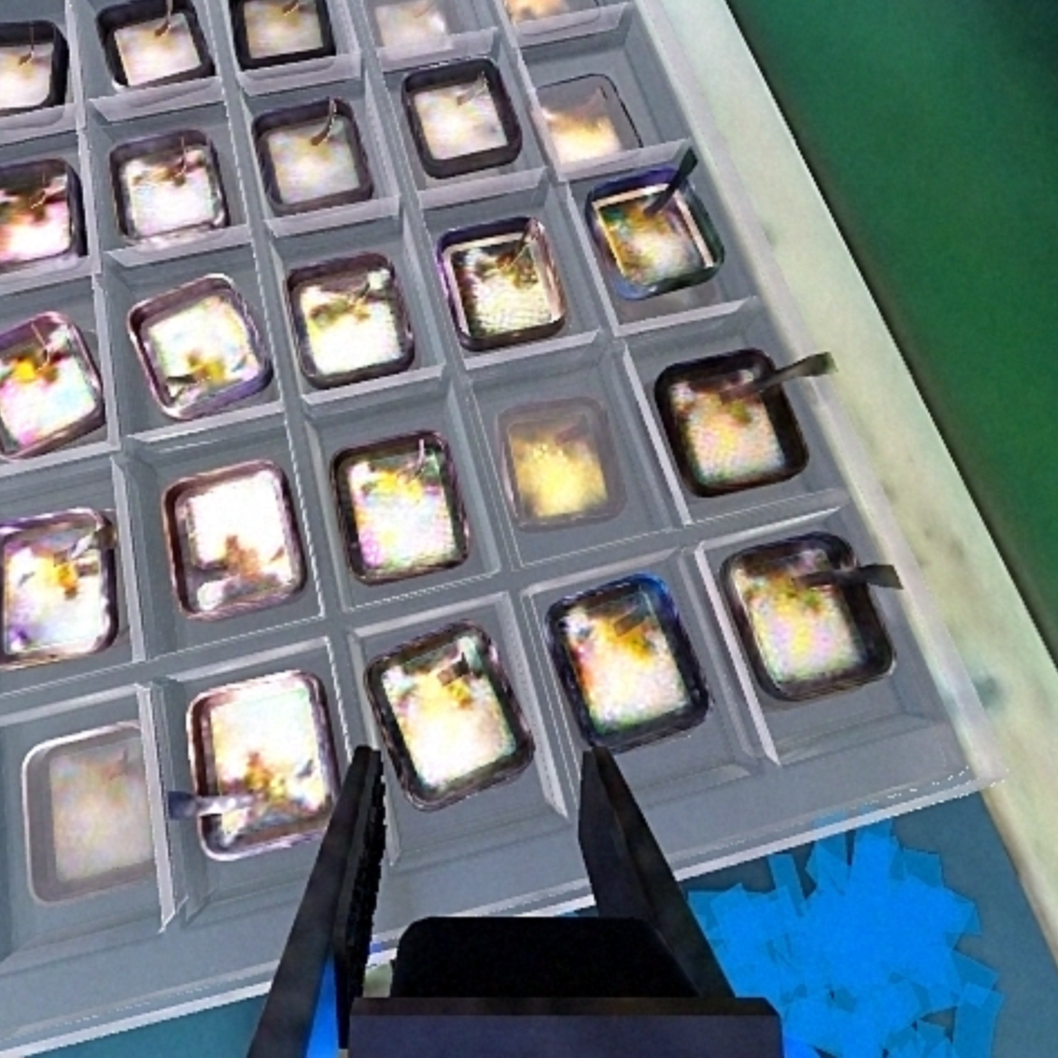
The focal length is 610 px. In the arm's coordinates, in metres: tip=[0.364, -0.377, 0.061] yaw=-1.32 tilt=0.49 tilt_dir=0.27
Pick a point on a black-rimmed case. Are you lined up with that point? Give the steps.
Black-rimmed case: at (711, 447)
Going straight down, the gripper lands at: (478, 775)
Offset right in the picture ≈ 0.078 m
Offset up in the picture ≈ 0.100 m
Picture right, in the arm's axes = (cos(yaw), sin(yaw)) = (cos(-1.32), sin(-1.32)) = (0.248, -0.969)
Picture up, in the arm's axes = (-sin(yaw), cos(yaw)) = (0.969, 0.248)
Move = offset right × picture right + offset up × picture up = 0.078 × (0.248, -0.969) + 0.100 × (0.969, 0.248) = (0.116, -0.051) m
New position = tip + move = (0.364, -0.377) + (0.116, -0.051) = (0.480, -0.428) m
Length of the move = √(0.116² + (-0.051)²) = 0.127 m
Lined up (within 0.02 m)? 0.127 ≥ 0.02, so no
